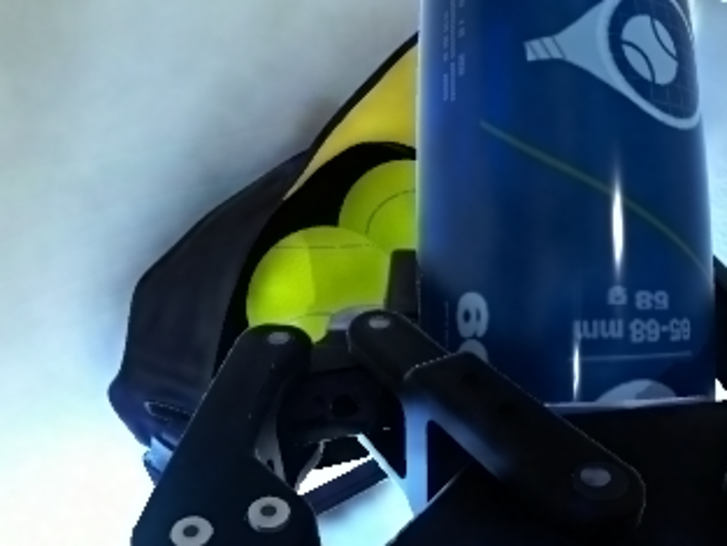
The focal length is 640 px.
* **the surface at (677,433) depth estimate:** 0.087 m
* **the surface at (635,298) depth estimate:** 0.115 m
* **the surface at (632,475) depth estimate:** 0.071 m
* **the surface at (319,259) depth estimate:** 0.233 m
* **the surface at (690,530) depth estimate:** 0.069 m
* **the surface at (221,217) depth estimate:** 0.254 m
